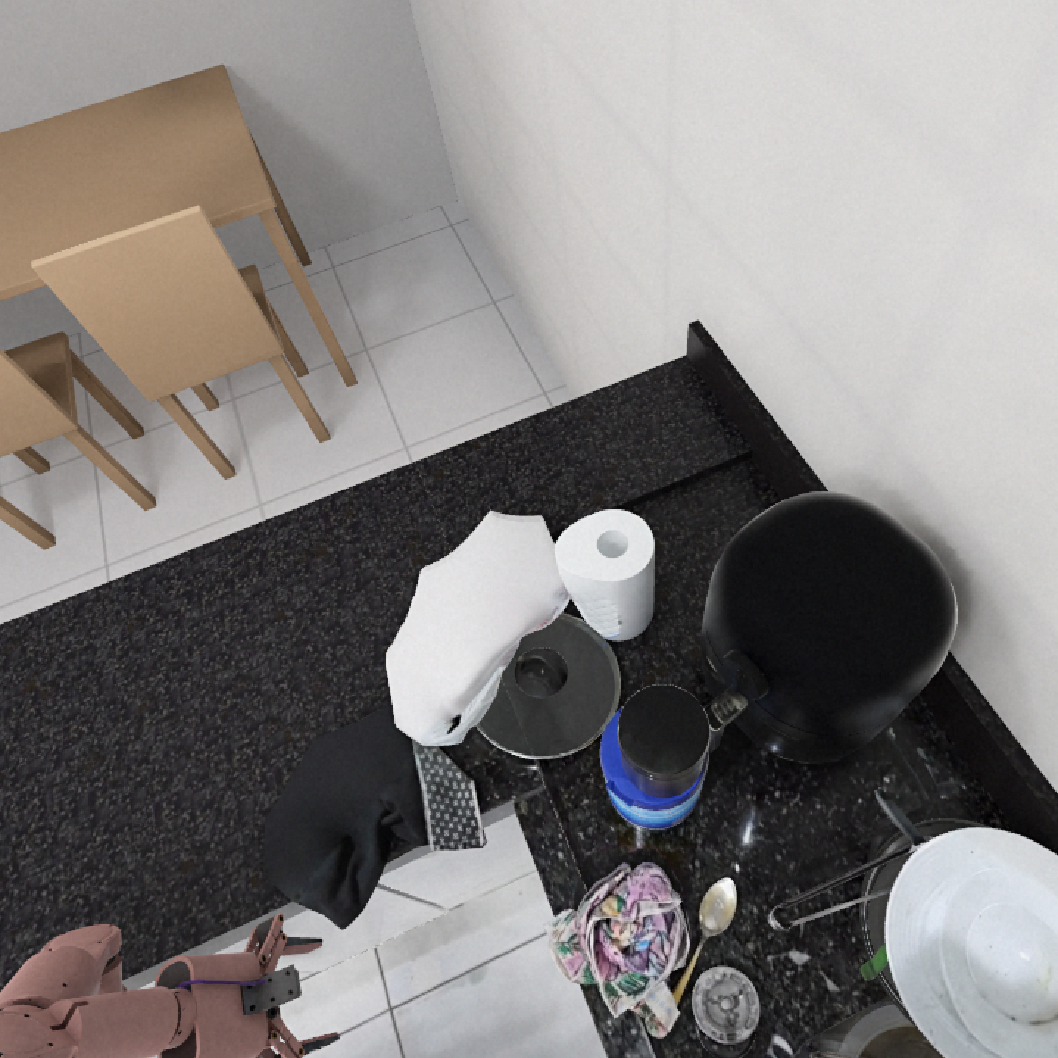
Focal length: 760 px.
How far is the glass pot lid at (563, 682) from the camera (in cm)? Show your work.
Physical size ~ 21.3 cm
Edges: (522, 756), (594, 629)
Apparent size = sqrt((594 - 522)**2 + (756 - 629)**2) = 146 px
Distance = focal length * physical size / apparent size = 760 * 21.3 / 146 = 110.9 cm
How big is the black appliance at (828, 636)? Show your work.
Physical size ~ 33.9 cm
Edges: (813, 763), (845, 494)
Apparent size = sqrt((845 - 813)**2 + (763 - 494)**2) = 271 px
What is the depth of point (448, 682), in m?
0.994
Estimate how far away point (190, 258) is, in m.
1.868
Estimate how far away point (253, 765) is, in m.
1.065
